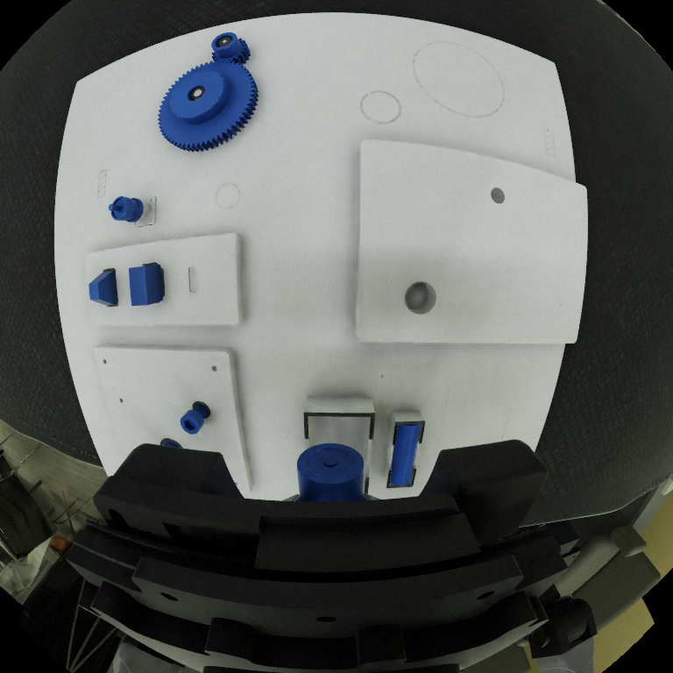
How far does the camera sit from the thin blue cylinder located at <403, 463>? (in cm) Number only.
17.2
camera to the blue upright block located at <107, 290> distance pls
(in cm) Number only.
14.0
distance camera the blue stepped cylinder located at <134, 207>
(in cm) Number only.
12.6
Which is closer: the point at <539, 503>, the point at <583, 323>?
point at <583, 323>
